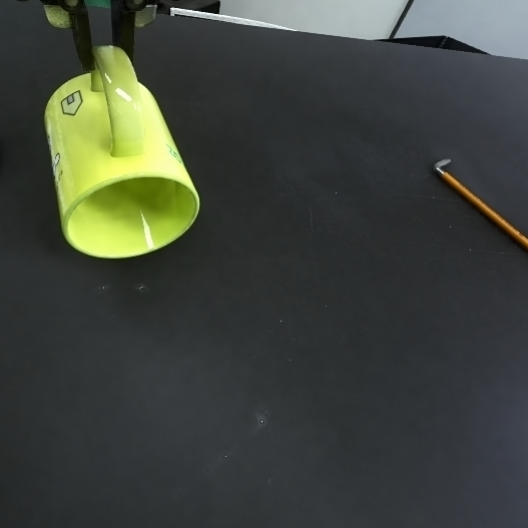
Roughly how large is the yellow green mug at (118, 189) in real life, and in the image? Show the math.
True size ≈ 12.3 cm
Endpoints: (70, 80), (147, 252)
Apparent size = sqrt((147 - 70)^2 + (252 - 80)^2) = 188 px
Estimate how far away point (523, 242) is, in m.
0.353
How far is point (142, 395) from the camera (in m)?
0.222
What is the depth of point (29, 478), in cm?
19.0
